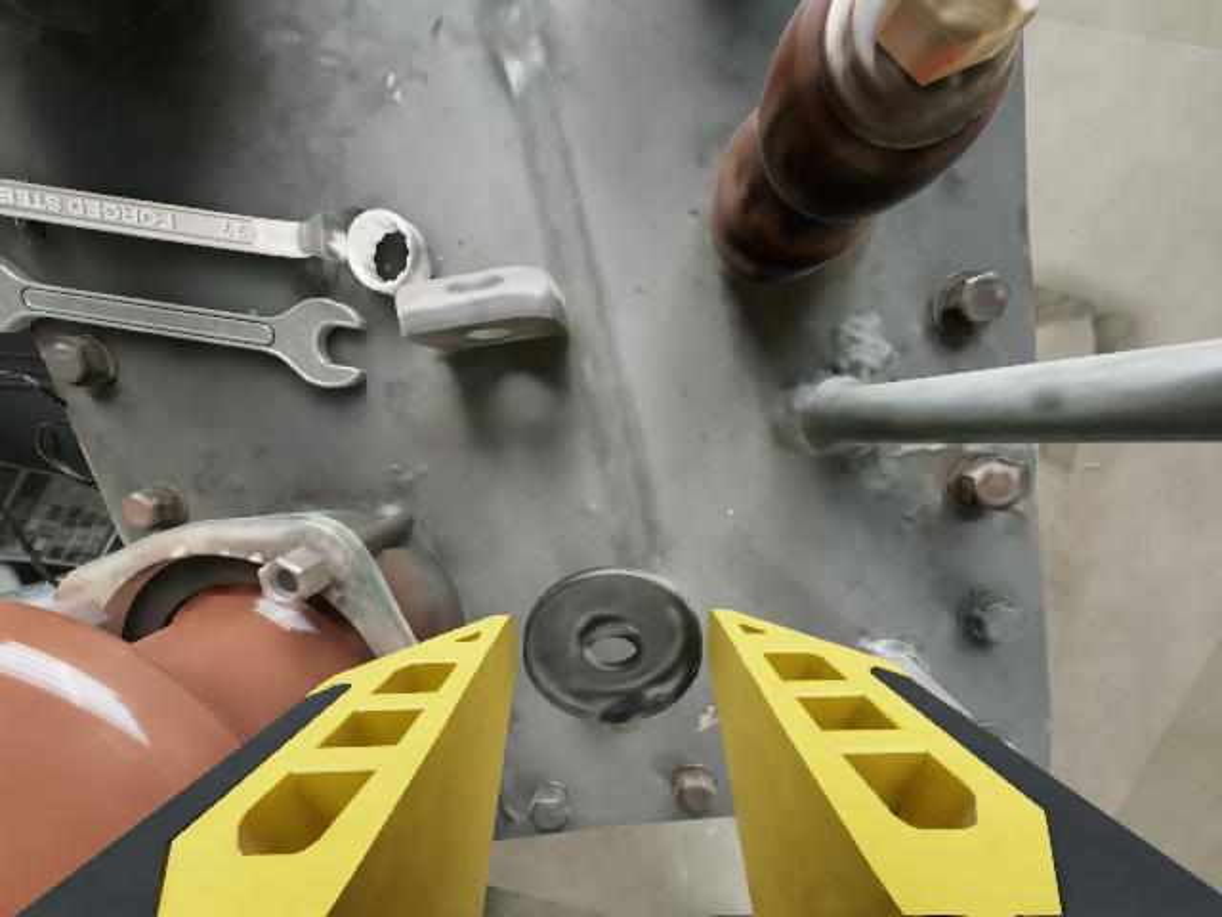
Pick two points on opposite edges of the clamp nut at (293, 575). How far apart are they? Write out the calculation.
Real size ≈ 1.4 cm
Edge pixels: (282, 556), (307, 597)
Apparent size = √((307 - 282)² + (597 - 556)²) = 48 px
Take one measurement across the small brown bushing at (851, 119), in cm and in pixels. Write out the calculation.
Real size ≈ 4.3 cm
Edge pixels: (766, 78), (950, 168)
Apparent size = √((950 - 766)² + (168 - 78)²) = 205 px
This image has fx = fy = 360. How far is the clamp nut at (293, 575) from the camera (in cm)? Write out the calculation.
Distance from the camera = focal length · real size / apparent size = 360 · 1.4 / 48 = 10.5 cm
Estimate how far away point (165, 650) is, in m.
0.103
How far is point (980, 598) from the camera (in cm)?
14.9
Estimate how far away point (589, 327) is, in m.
0.143
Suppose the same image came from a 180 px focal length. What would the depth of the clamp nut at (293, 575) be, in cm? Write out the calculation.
Distance from the camera = focal length · real size / apparent size = 180 · 1.4 / 48 = 5.2 cm
